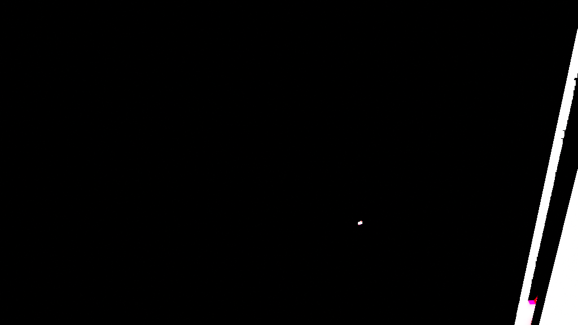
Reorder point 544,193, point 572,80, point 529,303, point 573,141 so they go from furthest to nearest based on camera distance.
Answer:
point 529,303 → point 544,193 → point 573,141 → point 572,80

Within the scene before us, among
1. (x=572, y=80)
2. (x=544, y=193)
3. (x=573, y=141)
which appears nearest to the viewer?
(x=572, y=80)

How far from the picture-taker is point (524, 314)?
1740mm

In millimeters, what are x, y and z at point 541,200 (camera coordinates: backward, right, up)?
(-1540, 1140, -172)

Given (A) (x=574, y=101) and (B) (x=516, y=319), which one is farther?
(B) (x=516, y=319)

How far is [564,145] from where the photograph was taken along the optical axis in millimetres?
1414

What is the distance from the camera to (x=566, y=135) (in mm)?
1398

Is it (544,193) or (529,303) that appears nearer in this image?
(544,193)

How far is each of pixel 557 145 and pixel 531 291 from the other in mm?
760

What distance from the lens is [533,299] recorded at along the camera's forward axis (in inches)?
67.09

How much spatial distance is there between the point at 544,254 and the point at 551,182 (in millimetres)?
376

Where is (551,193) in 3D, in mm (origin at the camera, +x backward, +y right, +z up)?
(-1493, 1148, -135)

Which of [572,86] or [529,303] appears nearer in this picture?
[572,86]

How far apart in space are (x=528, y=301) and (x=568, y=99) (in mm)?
1013

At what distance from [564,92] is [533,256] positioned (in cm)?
77.2

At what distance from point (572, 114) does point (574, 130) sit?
7.2 centimetres

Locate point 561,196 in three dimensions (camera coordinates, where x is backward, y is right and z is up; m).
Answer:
(-1.498, 1.196, -0.147)

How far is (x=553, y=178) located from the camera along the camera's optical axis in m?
1.468

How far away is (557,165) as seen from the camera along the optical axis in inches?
56.91

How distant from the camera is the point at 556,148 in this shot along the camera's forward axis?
143.1 cm

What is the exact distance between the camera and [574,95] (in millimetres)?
1339

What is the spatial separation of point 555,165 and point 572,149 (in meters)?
0.087

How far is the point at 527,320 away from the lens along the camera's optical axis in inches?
69.07
